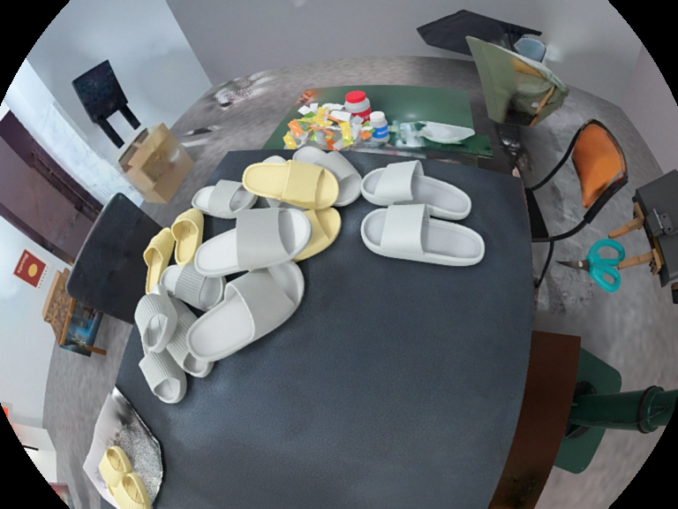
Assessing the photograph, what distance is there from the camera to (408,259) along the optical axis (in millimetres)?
486

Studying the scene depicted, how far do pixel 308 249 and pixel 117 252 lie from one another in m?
0.90

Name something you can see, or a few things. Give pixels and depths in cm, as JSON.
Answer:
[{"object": "large grey slipper", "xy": [232, 321], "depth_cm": 47.0}, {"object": "light grey slipper", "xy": [438, 247], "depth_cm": 46.8}, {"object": "orange chair", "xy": [598, 146], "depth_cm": 54.6}]

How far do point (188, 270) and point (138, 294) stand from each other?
0.70m

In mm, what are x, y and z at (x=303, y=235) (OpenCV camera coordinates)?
(-67, -35, 472)

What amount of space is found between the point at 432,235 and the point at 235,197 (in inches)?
20.86

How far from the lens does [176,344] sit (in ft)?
1.45

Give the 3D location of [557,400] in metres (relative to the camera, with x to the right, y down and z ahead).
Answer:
(0.710, 0.475, 0.512)

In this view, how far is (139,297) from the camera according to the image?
36.05 inches

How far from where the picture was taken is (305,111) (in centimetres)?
86.0

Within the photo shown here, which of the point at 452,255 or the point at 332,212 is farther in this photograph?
the point at 332,212

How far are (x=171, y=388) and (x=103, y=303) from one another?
677mm

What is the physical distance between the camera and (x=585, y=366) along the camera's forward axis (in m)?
0.64

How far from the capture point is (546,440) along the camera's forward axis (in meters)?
0.46

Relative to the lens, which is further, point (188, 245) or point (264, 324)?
point (188, 245)

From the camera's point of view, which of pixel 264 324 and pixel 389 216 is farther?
pixel 389 216

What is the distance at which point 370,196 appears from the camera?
0.55 metres

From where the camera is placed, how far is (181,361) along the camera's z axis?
1.412 ft
